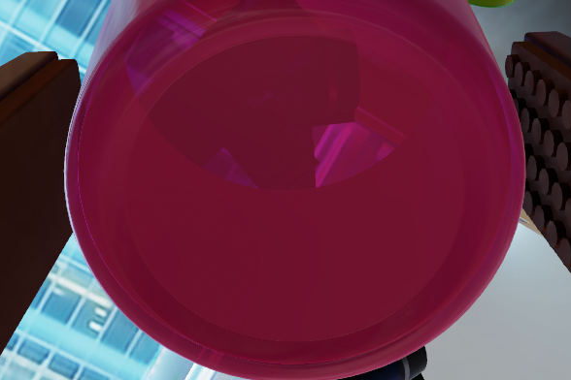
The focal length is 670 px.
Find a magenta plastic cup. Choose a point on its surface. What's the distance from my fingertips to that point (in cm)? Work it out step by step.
Where the fingertips would meet: at (291, 107), depth ≈ 9.9 cm
Magenta plastic cup: at (244, 26), depth ≈ 6.6 cm
Ahead = object depth - fingertip depth = 6.6 - 9.9 = -3.3 cm
Right of the fingertips ≈ -0.5 cm
Down from the fingertips ≈ -0.5 cm
Distance = sqrt(ahead^2 + right^2 + down^2) = sqrt((-3.3)^2 + (-0.5)^2 + (-0.5)^2) = 3.4 cm
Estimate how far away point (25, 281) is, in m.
0.071
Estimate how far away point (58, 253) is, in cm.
8.1
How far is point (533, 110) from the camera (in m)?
0.082
